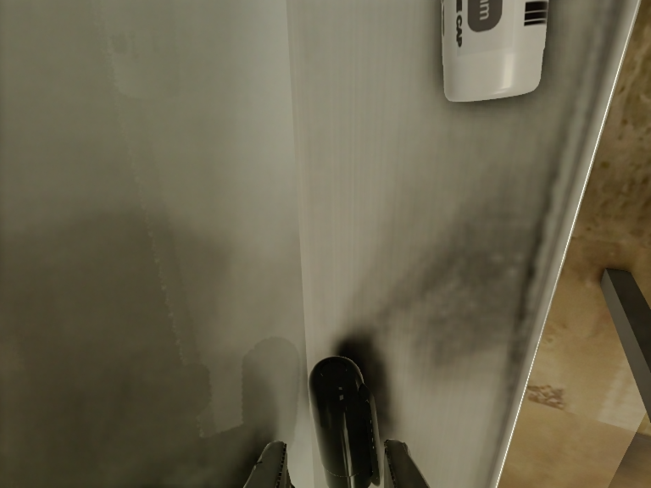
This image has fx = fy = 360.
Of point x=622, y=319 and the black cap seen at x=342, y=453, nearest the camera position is the black cap seen at x=342, y=453.
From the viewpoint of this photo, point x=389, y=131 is seventy-five millimetres away.
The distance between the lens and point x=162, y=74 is forty-seven millimetres.
